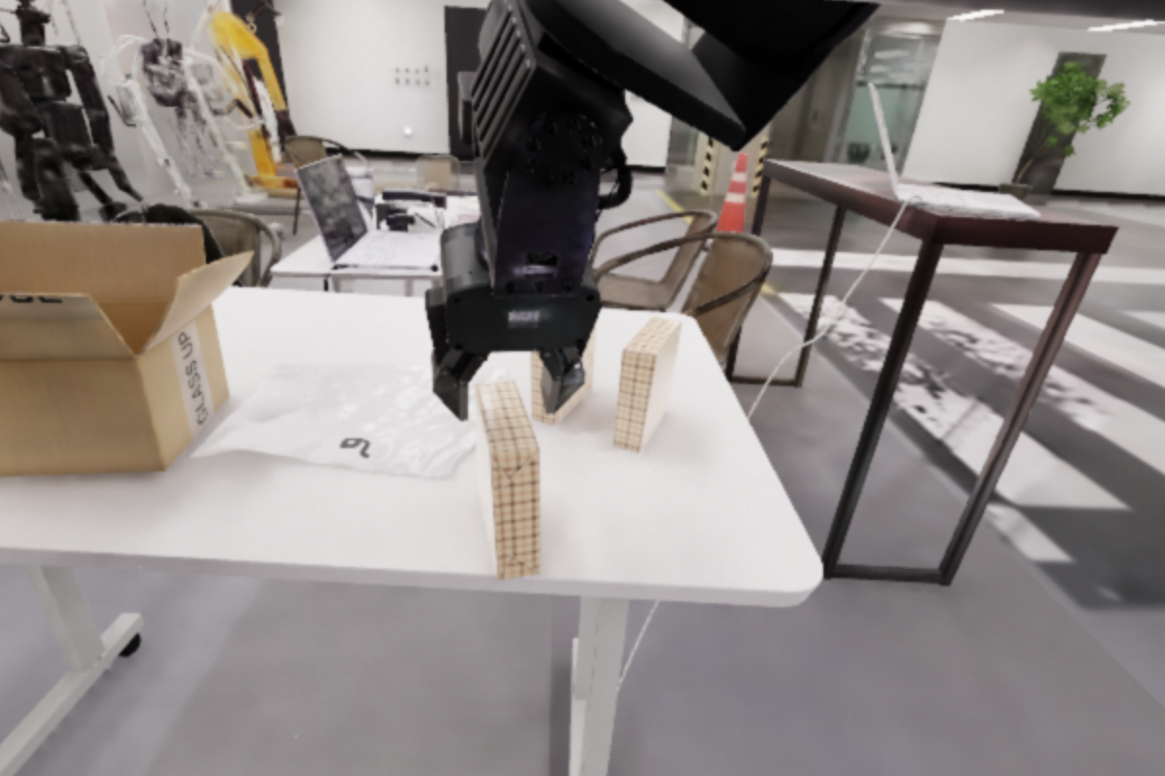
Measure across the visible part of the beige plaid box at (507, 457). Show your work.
Real size ≈ 13.6 cm
Endpoints: (504, 382), (513, 577)
Size in the image = √((513 - 504)² + (577 - 382)²) = 195 px
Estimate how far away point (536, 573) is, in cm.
38.9
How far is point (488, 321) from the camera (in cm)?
30.2
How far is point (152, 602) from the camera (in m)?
1.31
